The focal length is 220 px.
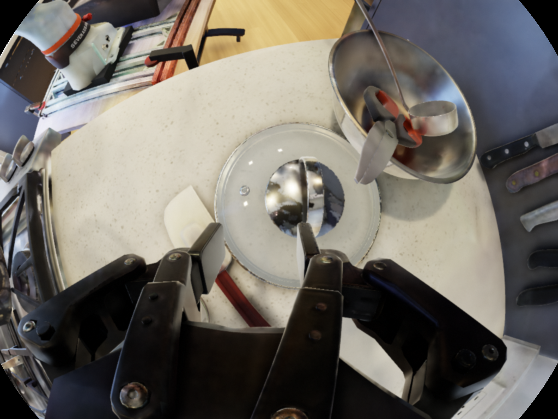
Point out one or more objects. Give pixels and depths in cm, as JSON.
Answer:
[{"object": "round utensil", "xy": [426, 121], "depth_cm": 19.1}, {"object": "kitchen knife", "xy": [513, 151], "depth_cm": 17.0}, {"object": "kitchen shears", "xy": [373, 160], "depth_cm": 13.1}]

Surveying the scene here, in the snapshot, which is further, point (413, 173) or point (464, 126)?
point (464, 126)

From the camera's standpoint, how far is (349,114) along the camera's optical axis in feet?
0.520

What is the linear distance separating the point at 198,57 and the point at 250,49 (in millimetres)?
381

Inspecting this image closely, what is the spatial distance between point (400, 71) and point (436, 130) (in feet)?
0.357

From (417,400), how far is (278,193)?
0.176 meters

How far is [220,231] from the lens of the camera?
0.114 metres

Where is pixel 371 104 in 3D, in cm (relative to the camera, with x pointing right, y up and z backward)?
(9.2, 10.4, -18.7)

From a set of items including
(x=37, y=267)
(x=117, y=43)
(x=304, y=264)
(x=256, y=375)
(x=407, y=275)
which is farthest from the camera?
(x=117, y=43)

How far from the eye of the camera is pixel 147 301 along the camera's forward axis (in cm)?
4.5

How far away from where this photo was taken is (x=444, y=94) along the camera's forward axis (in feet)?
0.667

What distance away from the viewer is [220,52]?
124.6 cm

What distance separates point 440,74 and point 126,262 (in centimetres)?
35.4

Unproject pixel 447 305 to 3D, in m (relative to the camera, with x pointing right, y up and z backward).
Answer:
(0.048, -0.027, -0.045)

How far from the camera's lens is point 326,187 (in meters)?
0.195

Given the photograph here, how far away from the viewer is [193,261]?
0.083 meters

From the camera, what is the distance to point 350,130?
0.186m

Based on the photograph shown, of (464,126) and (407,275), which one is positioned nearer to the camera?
(407,275)
